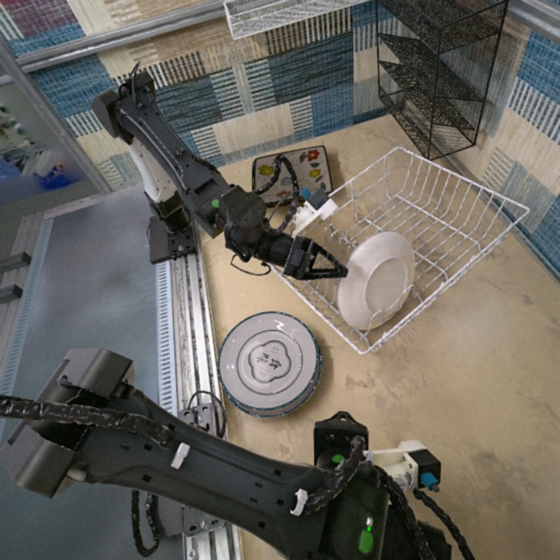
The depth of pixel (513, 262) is 0.74 meters.
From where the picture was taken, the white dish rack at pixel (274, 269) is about 0.70 meters away.
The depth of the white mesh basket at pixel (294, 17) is 0.85 meters.
